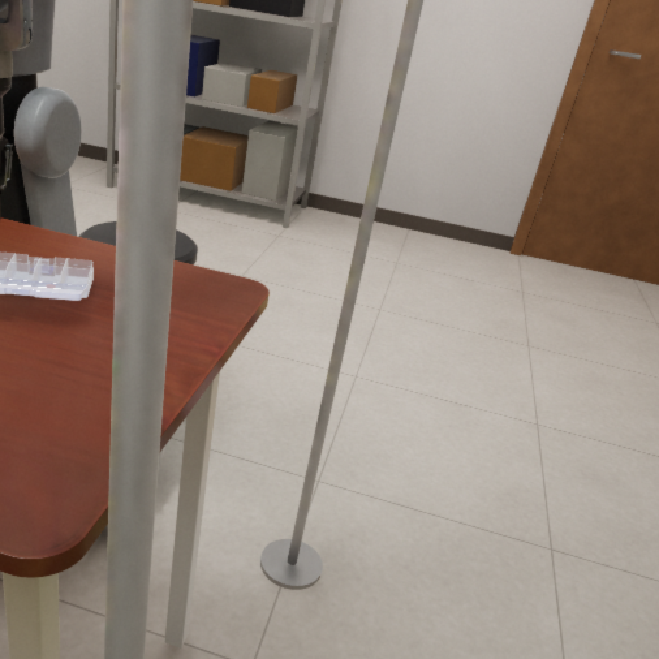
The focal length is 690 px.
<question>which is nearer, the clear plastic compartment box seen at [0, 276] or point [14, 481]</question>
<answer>point [14, 481]</answer>
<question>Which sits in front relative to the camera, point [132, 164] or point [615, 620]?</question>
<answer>point [132, 164]</answer>
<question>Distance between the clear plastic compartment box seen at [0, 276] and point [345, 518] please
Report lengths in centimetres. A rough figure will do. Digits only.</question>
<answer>110</answer>
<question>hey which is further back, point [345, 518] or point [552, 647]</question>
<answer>point [345, 518]</answer>
